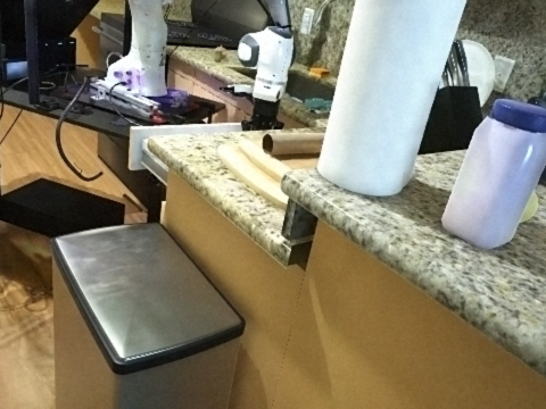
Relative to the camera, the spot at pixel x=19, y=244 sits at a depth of 209 cm.
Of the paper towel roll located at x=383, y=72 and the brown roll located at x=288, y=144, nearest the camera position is the paper towel roll.
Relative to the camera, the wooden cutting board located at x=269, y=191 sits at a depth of 90 cm.
